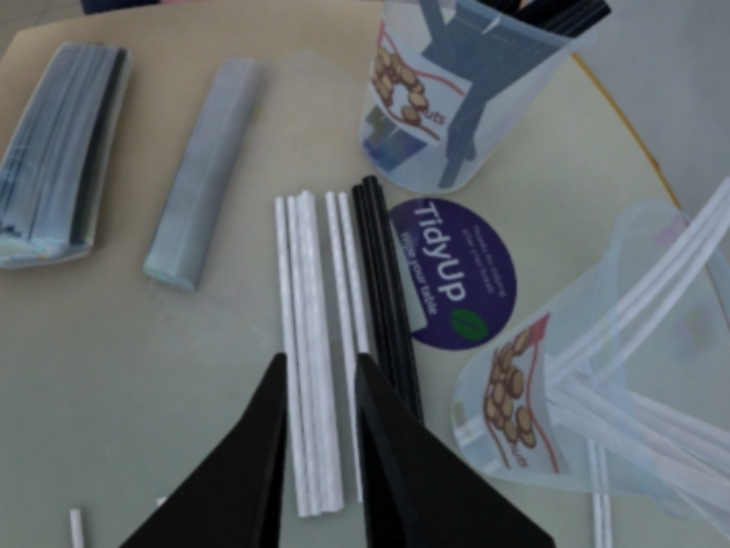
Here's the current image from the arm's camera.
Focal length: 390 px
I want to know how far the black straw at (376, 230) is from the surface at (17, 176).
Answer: 24.8cm
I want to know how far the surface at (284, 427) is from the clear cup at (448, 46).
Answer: 18.7cm
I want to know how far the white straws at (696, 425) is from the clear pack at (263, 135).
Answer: 32.1cm
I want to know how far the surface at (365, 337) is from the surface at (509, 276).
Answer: 12.6cm
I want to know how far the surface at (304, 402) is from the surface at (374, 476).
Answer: 12.2cm
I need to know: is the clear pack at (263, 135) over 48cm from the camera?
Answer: no
